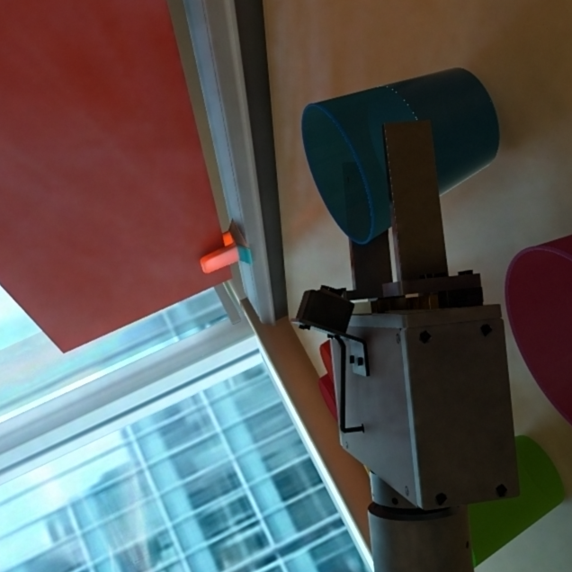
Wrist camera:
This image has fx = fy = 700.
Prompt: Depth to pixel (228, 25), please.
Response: 684 mm.

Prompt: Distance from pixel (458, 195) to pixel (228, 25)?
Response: 343 mm.

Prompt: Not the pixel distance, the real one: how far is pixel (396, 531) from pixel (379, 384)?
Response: 76 mm.

